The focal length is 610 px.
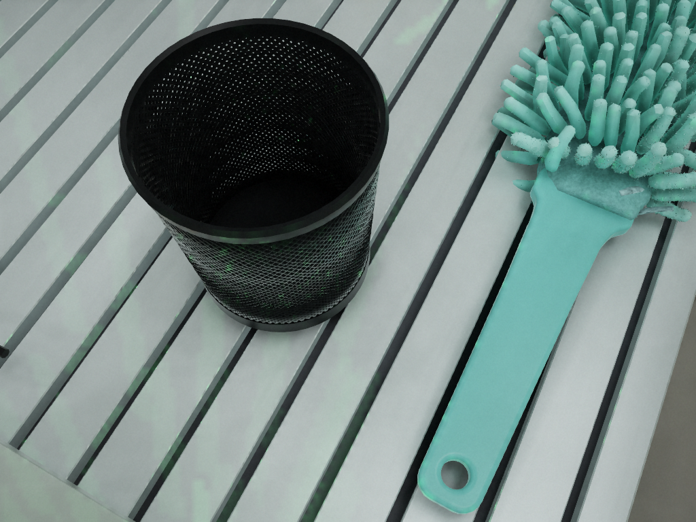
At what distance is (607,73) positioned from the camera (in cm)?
28.3

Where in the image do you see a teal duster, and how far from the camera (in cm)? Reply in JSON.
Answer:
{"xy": [604, 108], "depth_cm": 26.1}

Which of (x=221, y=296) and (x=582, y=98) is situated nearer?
(x=221, y=296)

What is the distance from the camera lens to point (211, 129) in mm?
248

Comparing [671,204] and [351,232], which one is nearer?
[351,232]

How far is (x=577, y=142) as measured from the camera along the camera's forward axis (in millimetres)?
284

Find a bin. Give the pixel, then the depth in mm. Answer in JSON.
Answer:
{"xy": [256, 275], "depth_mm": 208}

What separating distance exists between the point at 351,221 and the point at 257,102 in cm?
7.8

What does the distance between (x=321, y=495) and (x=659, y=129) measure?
8.29 inches

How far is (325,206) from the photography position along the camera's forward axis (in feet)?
0.593

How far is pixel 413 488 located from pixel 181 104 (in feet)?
0.572

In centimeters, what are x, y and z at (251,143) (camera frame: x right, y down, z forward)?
(-4.2, -5.1, 26.8)

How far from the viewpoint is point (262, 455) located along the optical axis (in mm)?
253

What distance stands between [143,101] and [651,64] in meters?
0.220

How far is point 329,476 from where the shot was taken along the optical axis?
0.249 m

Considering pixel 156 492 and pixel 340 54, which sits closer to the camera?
pixel 340 54

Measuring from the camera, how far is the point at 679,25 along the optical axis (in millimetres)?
274

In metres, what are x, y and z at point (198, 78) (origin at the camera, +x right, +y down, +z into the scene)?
(-0.055, -0.067, 0.225)

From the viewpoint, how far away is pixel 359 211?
8.03 inches
